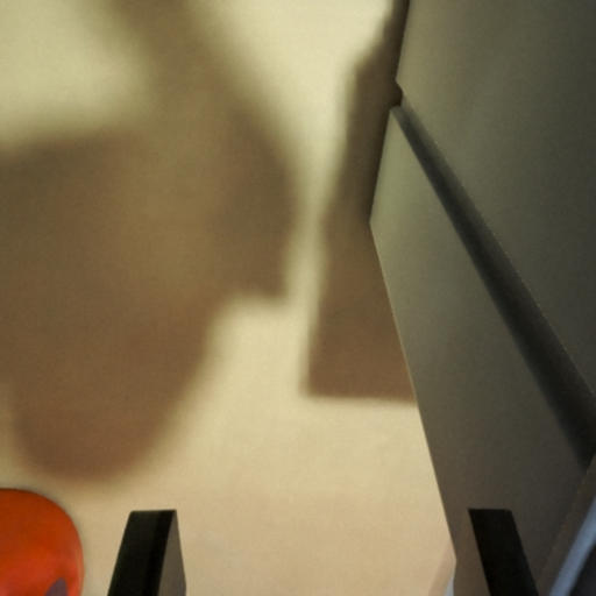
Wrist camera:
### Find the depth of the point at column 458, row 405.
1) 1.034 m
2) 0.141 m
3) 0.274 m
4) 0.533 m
3) 0.274 m

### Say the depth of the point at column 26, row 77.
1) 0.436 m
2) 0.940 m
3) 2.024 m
1) 0.436 m

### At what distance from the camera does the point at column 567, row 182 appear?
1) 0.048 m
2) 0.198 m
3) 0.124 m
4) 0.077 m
2) 0.198 m

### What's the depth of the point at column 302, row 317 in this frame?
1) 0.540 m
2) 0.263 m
1) 0.540 m

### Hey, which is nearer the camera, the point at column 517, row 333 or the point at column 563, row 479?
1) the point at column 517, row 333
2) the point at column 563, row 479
2) the point at column 563, row 479

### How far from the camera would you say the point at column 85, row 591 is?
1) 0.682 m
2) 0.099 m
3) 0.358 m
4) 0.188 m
1) 0.682 m

